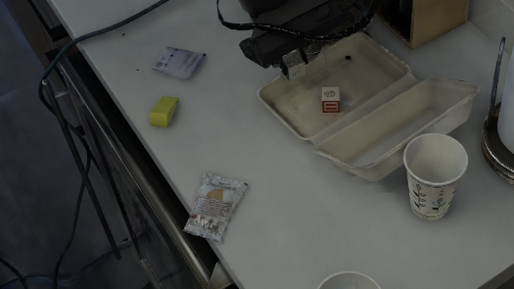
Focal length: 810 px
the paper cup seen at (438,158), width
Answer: 0.08m.
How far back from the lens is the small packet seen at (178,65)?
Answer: 1.43m.
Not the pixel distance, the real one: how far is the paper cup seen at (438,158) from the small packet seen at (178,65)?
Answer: 0.50m.
